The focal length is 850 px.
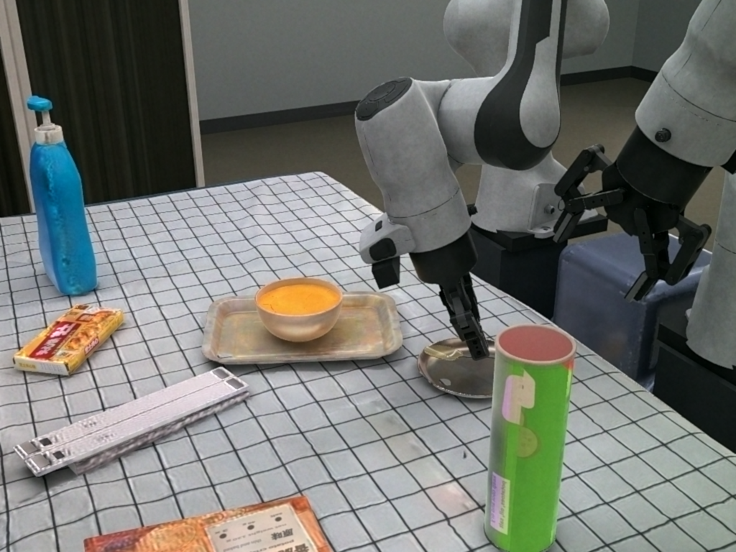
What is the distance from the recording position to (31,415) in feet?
3.189

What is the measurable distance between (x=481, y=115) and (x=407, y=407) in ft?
1.130

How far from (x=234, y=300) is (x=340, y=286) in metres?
0.169

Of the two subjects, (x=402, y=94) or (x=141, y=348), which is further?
(x=141, y=348)

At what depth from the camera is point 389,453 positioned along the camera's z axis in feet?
2.989

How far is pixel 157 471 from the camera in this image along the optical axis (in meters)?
0.883

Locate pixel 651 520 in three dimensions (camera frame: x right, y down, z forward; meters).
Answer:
(0.271, 0.234, 0.811)

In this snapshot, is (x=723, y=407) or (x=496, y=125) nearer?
(x=496, y=125)

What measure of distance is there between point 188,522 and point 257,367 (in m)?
0.344

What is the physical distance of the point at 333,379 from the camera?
1039 mm

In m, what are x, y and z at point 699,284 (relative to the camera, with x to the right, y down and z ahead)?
(0.430, 0.011, 1.100)

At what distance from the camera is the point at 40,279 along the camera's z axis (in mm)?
1316

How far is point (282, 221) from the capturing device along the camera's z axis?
1530mm

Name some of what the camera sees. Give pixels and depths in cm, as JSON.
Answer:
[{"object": "yellow snack box", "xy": [50, 350], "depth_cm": 107.2}, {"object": "green chip can", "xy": [543, 410], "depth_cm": 70.4}, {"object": "blue pump bottle", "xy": [61, 173], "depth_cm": 118.9}, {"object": "spoon", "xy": [440, 350], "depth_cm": 106.4}, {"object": "long white slab", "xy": [164, 417], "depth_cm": 93.9}]

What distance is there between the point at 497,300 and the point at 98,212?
0.784 m

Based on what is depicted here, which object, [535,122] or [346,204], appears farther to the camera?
[346,204]

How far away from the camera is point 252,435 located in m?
0.937

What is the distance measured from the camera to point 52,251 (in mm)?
1235
